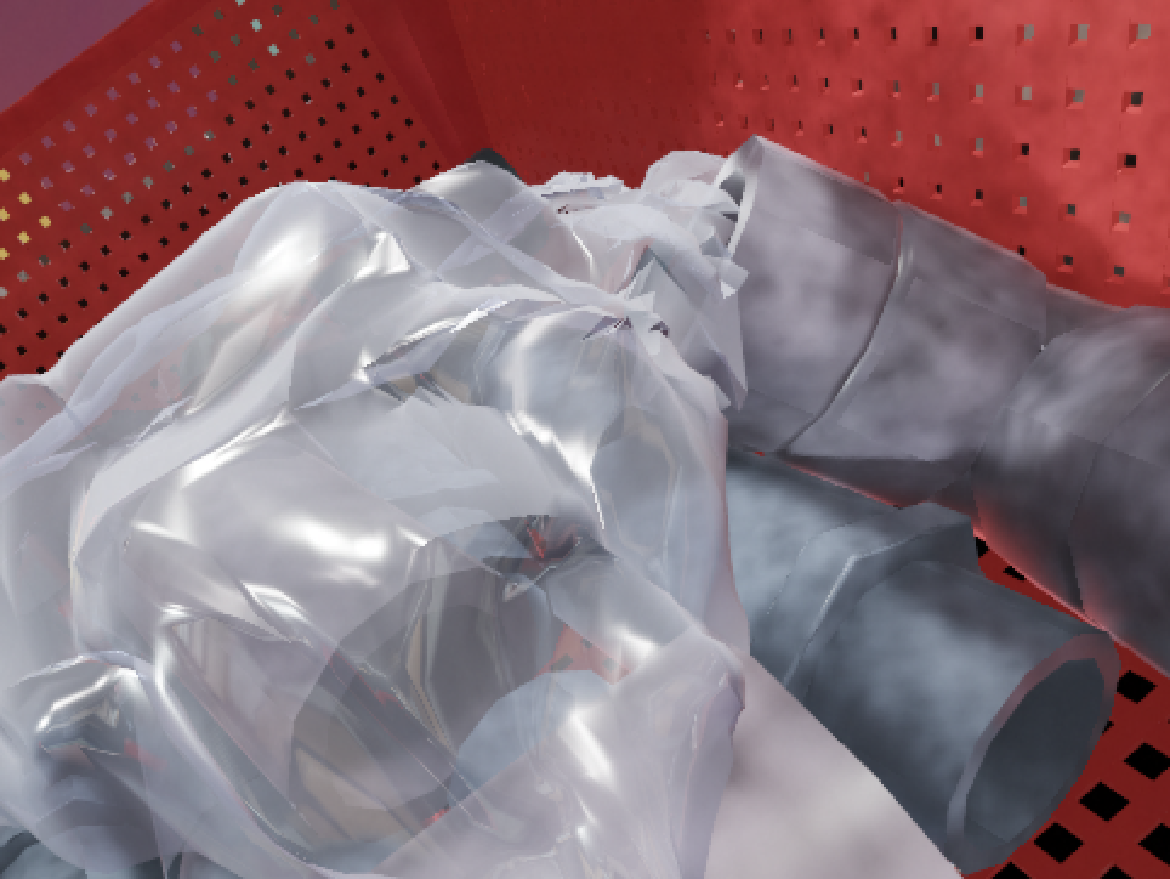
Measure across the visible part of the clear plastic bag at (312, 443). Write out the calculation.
Real size ~ 4.3 cm
Endpoints: (247, 878), (352, 184)
Apparent size = sqrt((352 - 247)**2 + (878 - 184)**2) = 702 px
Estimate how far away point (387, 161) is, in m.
0.297
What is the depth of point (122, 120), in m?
0.268
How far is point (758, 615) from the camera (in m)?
0.109
